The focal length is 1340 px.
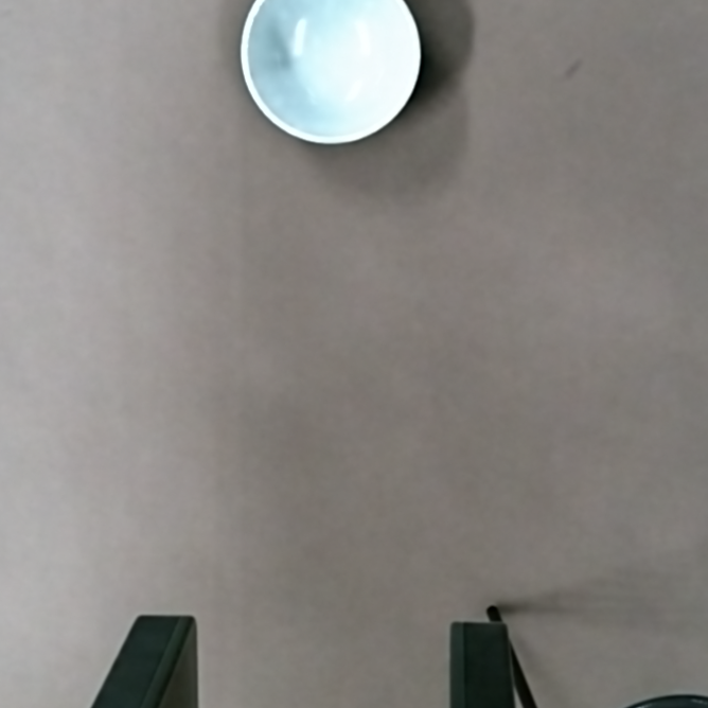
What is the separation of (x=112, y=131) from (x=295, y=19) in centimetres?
8.8

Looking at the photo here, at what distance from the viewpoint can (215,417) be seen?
0.562 m

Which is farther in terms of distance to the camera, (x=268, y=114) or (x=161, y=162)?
(x=161, y=162)

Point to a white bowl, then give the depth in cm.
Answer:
[299,56], 51.3 cm

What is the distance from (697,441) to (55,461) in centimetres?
26.7

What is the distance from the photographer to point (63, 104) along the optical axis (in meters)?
0.536

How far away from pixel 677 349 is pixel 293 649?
208 millimetres

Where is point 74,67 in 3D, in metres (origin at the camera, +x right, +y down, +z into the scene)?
(-0.110, -0.114, 0.531)

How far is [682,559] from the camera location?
55.3cm

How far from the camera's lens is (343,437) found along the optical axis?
21.94 inches

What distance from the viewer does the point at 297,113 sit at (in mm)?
508

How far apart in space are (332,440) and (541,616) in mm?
115

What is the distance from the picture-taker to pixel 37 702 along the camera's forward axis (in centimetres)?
60.5

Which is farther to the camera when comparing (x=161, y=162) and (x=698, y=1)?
(x=161, y=162)

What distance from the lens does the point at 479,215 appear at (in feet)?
1.727

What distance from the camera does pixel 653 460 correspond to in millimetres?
544

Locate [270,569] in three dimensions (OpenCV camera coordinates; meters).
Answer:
(-0.035, 0.091, 0.576)

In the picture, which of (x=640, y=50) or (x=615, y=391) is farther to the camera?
(x=615, y=391)
